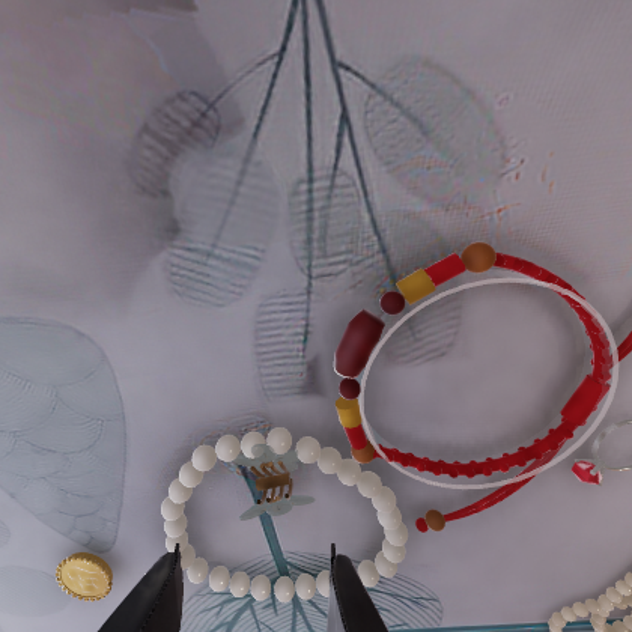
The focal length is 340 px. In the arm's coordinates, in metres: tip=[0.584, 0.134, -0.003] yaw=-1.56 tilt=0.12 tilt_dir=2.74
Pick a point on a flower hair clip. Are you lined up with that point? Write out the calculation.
Flower hair clip: at (271, 462)
Going straight down, the gripper lands at: (260, 513)
Error right in the picture ≈ 0.003 m
Error up in the picture ≈ 0.011 m
Picture right, in the arm's axes = (cos(yaw), sin(yaw)) = (cos(-1.56), sin(-1.56)) = (0.011, -1.000)
Picture up, in the arm's axes = (-sin(yaw), cos(yaw)) = (1.000, 0.011)
Move = error right × picture right + error up × picture up = 0.003 × (0.011, -1.000) + 0.011 × (1.000, 0.011) = (0.011, -0.003) m
New position = tip + move = (0.584, 0.134) + (0.011, -0.003) = (0.595, 0.131) m
Distance to move = √(0.011² + (-0.003)²) = 0.011 m
Lined up (within 0.02 m)? 0.011 < 0.02, so yes
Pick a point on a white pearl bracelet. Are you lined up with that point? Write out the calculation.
White pearl bracelet: at (279, 435)
Going straight down, the gripper lands at: (260, 513)
Error right in the picture ≈ 0.005 m
Error up in the picture ≈ 0.020 m
Picture right, in the arm's axes = (cos(yaw), sin(yaw)) = (cos(-1.56), sin(-1.56)) = (0.011, -1.000)
Picture up, in the arm's axes = (-sin(yaw), cos(yaw)) = (1.000, 0.011)
Move = error right × picture right + error up × picture up = 0.005 × (0.011, -1.000) + 0.020 × (1.000, 0.011) = (0.020, -0.005) m
New position = tip + move = (0.584, 0.134) + (0.020, -0.005) = (0.604, 0.129) m
Distance to move = √(0.020² + (-0.005)²) = 0.021 m
Lined up (within 0.02 m)? 0.021 ≥ 0.02, so no
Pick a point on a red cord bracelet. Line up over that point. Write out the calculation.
Red cord bracelet: at (453, 273)
Going straight down, the gripper lands at: (260, 513)
Error right in the picture ≈ 0.041 m
Error up in the picture ≈ 0.068 m
Picture right, in the arm's axes = (cos(yaw), sin(yaw)) = (cos(-1.56), sin(-1.56)) = (0.011, -1.000)
Picture up, in the arm's axes = (-sin(yaw), cos(yaw)) = (1.000, 0.011)
Move = error right × picture right + error up × picture up = 0.041 × (0.011, -1.000) + 0.068 × (1.000, 0.011) = (0.068, -0.040) m
New position = tip + move = (0.584, 0.134) + (0.068, -0.040) = (0.652, 0.094) m
Distance to move = √(0.068² + (-0.040)²) = 0.079 m
Lined up to begin with (within 0.02 m)? 0.079 ≥ 0.02, so no
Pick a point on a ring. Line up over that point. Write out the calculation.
Ring: at (589, 476)
Going straight down, the gripper lands at: (260, 513)
Error right in the picture ≈ 0.089 m
Error up in the picture ≈ 0.011 m
Picture right, in the arm's axes = (cos(yaw), sin(yaw)) = (cos(-1.56), sin(-1.56)) = (0.011, -1.000)
Picture up, in the arm's axes = (-sin(yaw), cos(yaw)) = (1.000, 0.011)
Move = error right × picture right + error up × picture up = 0.089 × (0.011, -1.000) + 0.011 × (1.000, 0.011) = (0.012, -0.089) m
New position = tip + move = (0.584, 0.134) + (0.012, -0.089) = (0.596, 0.045) m
Distance to move = √(0.012² + (-0.089)²) = 0.090 m
Lined up to begin with (within 0.02 m)? 0.090 ≥ 0.02, so no
